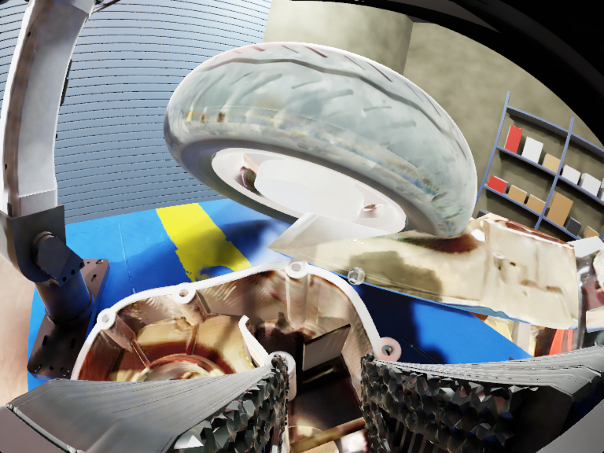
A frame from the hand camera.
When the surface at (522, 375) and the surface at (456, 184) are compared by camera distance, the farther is the surface at (456, 184).
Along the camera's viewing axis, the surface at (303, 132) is 164 mm out.
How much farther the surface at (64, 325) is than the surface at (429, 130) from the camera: 28 mm.
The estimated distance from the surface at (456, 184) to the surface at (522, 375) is 200 mm.
